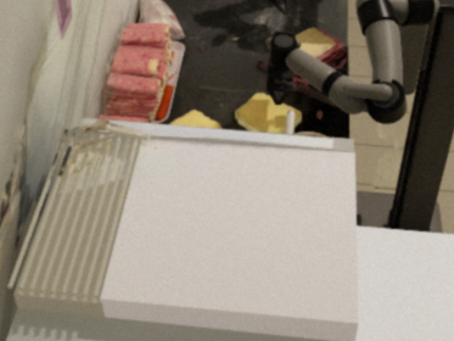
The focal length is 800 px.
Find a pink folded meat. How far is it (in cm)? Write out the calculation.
Location: (127, 65)
Opposite edges: (113, 64), (156, 67)
Size in the image = sqrt((156 - 113)**2 + (67 - 64)**2) = 43 px
True size ~ 11.8 cm
Depth = focal length * true size / size in the image = 800 * 11.8 / 43 = 219.5 cm
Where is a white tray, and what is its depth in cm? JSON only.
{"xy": [177, 63], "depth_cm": 236.2}
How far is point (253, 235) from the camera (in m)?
1.353
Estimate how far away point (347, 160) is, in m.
1.475
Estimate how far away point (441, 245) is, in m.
1.672
